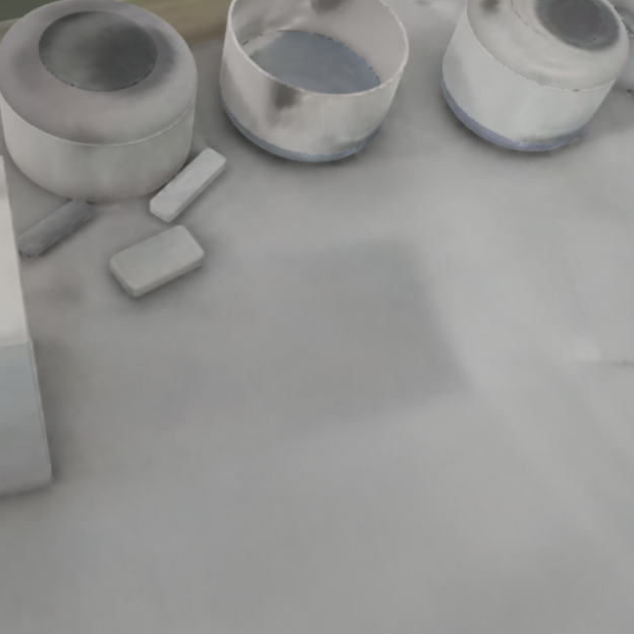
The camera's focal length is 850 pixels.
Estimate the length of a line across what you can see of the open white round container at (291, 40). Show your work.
True size ≈ 13.6 cm
Edge pixels: (225, 34), (393, 97)
Size in the image = √((393 - 225)² + (97 - 34)²) = 179 px
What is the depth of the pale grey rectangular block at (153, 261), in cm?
61.3
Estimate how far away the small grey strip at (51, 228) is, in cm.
63.2
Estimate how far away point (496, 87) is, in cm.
69.4
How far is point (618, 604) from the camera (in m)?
0.55
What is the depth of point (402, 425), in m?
0.58
